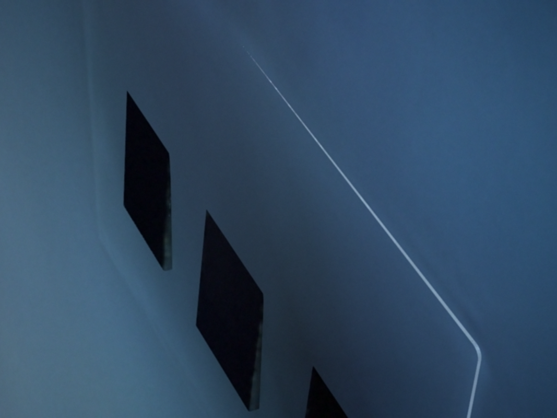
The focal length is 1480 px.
Q: How far is the spot at (240, 333) from where the picture was taken, in m? Tell me briefly.
A: 0.307 meters.
Q: What's the distance to the spot at (161, 241) from the camera position, in m? Tell me briefly.
A: Roughly 0.339 meters.
Q: Say whether the spot at (240, 310) is located less than 0.41 meters from the camera that shot this. True or false?
A: True
